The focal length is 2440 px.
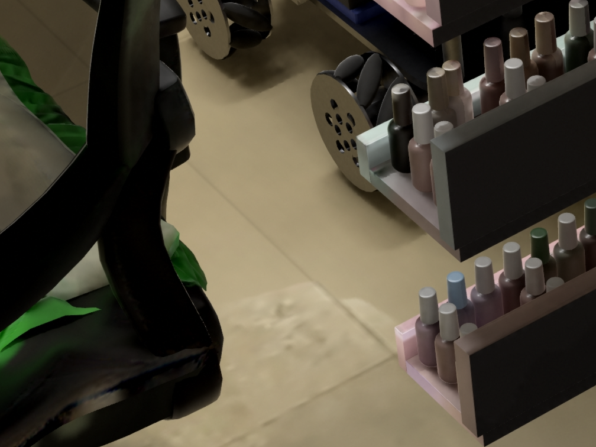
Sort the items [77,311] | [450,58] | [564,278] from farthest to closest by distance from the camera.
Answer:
[450,58], [564,278], [77,311]

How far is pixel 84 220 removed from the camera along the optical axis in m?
1.78

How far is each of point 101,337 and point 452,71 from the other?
1.100 feet

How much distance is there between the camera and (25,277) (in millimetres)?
1752

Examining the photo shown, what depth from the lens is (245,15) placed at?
2.74 m

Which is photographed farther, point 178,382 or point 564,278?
point 564,278

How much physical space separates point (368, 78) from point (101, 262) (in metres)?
0.74

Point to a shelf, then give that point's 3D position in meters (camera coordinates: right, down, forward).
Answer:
(560, 356), at (0.208, 0.105, 1.933)

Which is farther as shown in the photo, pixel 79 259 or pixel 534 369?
pixel 534 369

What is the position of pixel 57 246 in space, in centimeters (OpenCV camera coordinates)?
(-17.4, 1.7, 176.7)

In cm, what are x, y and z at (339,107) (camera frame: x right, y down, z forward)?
(4.4, -12.1, 255.0)

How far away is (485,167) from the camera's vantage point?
1773 millimetres

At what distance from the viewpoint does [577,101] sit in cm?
179.1

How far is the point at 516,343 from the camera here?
1895 mm

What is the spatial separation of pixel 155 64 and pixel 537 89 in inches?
11.01

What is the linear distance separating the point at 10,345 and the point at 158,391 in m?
0.12

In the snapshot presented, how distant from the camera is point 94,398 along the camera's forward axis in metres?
1.83

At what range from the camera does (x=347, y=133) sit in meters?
2.56
